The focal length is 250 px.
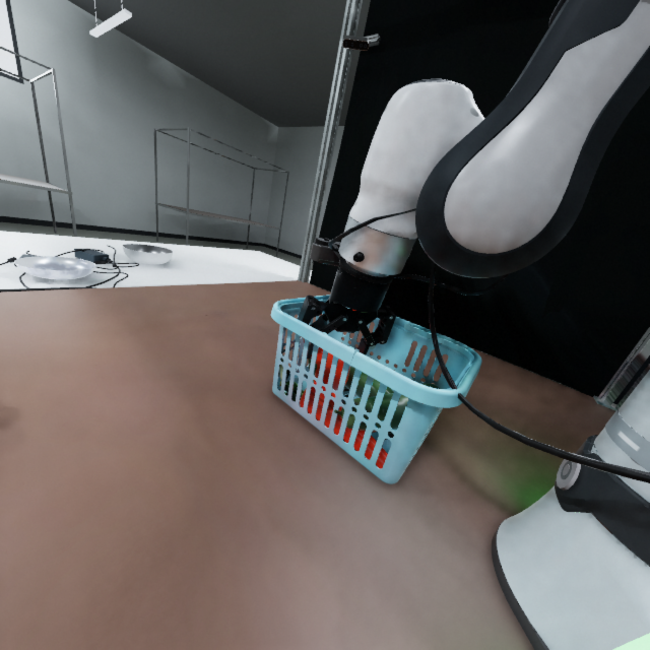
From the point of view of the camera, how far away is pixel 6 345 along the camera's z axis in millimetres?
393

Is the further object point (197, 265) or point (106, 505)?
point (197, 265)

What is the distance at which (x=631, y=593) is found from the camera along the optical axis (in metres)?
0.166

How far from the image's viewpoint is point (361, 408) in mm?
304

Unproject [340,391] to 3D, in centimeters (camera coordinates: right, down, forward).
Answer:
(2.0, 8.3, 31.8)

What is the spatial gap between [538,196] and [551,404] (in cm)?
66.2

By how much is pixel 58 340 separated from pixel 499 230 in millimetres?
631

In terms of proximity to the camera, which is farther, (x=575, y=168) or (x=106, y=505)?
(x=106, y=505)

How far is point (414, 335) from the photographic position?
41.9 centimetres

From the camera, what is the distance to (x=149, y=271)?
890mm

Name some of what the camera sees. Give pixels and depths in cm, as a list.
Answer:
- blue shopping basket (403, 449): 28.3 cm

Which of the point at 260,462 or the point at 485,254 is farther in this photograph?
the point at 260,462

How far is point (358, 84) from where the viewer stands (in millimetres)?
966

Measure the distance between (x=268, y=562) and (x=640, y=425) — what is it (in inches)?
11.97

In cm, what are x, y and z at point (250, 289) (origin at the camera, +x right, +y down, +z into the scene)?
(-27.5, -12.9, 93.6)

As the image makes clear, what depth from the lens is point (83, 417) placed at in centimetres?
30.7

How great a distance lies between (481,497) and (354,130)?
1200mm

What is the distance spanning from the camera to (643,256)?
0.617 m
